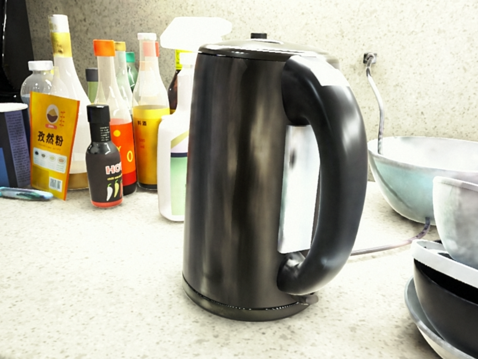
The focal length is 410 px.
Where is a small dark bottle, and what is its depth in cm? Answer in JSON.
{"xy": [104, 158], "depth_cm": 61.0}
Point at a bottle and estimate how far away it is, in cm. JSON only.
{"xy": [151, 85], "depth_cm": 66.8}
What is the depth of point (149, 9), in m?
0.80
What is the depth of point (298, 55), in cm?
30.7
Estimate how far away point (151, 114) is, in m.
0.68
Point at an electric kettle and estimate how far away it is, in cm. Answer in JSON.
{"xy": [280, 249], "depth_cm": 34.7}
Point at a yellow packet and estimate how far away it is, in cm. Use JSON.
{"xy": [45, 155], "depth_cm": 68.6}
